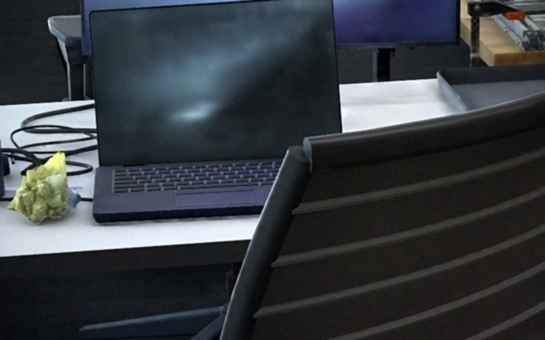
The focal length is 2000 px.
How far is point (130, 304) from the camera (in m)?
4.258
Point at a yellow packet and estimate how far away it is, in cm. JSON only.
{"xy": [55, 194], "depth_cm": 249.8}
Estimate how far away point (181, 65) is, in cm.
271.4
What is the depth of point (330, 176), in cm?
161.0
